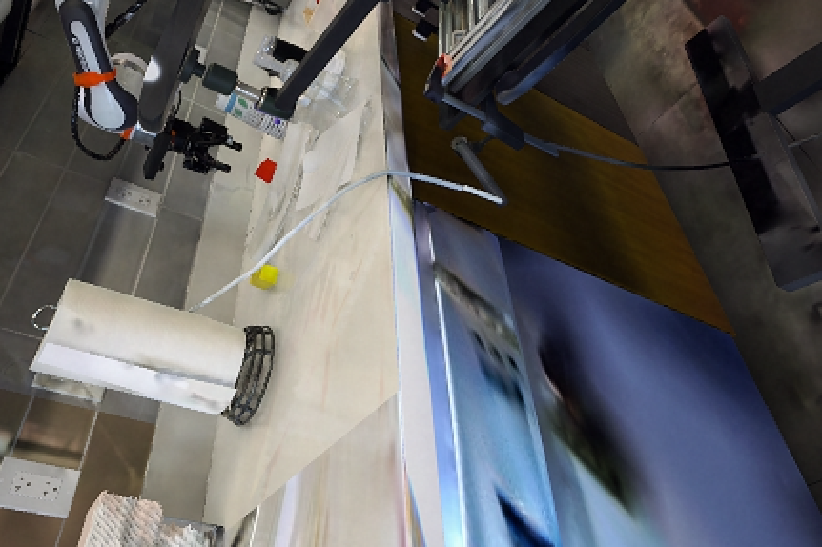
depth from camera for the clear soap dispenser at column 325, row 88
(A) 111.5 cm
(B) 299.2 cm
(C) 68.1 cm
(D) 182.7 cm
(A) 111.5 cm
Is the breadth of the white paper towel roll smaller than 20 cm?
(A) No
(B) Yes
(B) Yes
which one is more distant the white paper towel roll or the white paper sheet at column 311, row 191
(A) the white paper sheet
(B) the white paper towel roll
(A) the white paper sheet
Taking depth into account, what's the distance between the white paper towel roll at column 189, row 364 and the white paper sheet at column 311, row 191?
(A) 20.0 cm
(B) 37.3 cm
(C) 10.7 cm
(D) 69.7 cm
(B) 37.3 cm
What's the biggest dimension of the white paper towel roll?
(A) 72.4 cm
(B) 17.4 cm
(C) 45.0 cm
(D) 28.0 cm
(D) 28.0 cm
